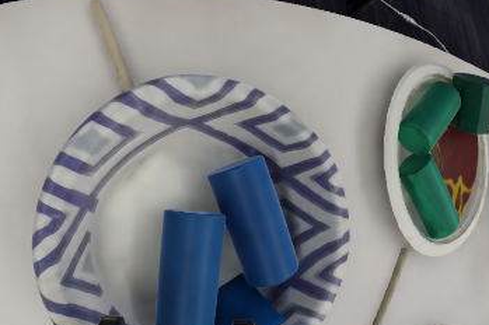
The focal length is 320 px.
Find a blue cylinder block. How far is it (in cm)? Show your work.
Position in the image: (192, 272)
Edge pixels: (158, 274), (218, 279)
Size in the image = sqrt((218 - 158)^2 + (279 - 274)^2) = 60 px
Real size: about 2.7 cm
Distance from the camera = focal length * real size / size in the image = 320 * 2.7 / 60 = 14.4 cm
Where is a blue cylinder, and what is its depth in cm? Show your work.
Position in the image: (248, 224)
Edge pixels: (233, 162), (276, 284)
Size in the image = sqrt((276 - 233)^2 + (284 - 162)^2) = 129 px
Real size: about 6.2 cm
Distance from the camera = focal length * real size / size in the image = 320 * 6.2 / 129 = 15.4 cm
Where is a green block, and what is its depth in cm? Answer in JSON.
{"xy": [472, 121], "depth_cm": 17.6}
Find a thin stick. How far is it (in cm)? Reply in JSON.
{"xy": [390, 292], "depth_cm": 20.6}
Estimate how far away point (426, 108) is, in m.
0.171
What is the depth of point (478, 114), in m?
0.169
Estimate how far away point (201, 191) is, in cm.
16.3
